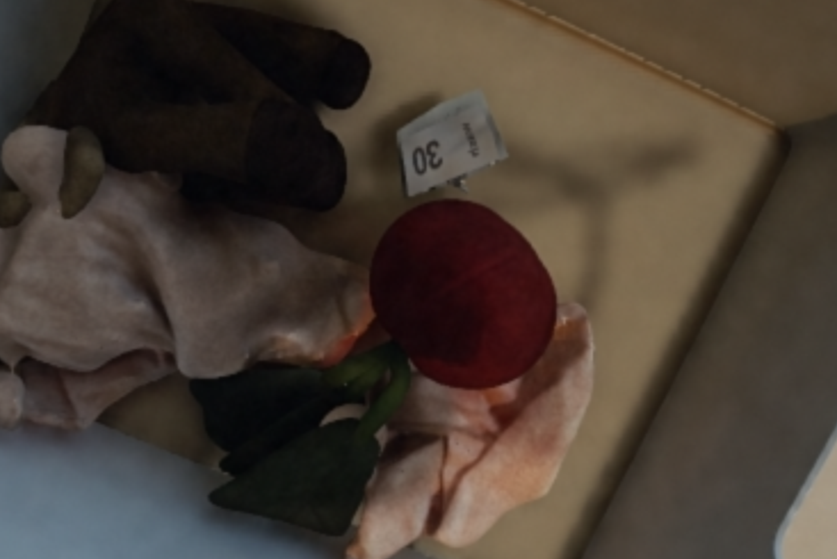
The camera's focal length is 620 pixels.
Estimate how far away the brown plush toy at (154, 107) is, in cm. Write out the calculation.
Real size ≈ 12.4 cm
Endpoints: (48, 84), (344, 149)
Size in the image = √((344 - 48)² + (149 - 84)²) = 303 px
Distance from the camera = focal length · real size / size in the image = 620 · 12.4 / 303 = 25.4 cm
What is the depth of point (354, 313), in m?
0.28
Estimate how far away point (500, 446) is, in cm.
26.0
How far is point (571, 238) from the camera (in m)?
0.31
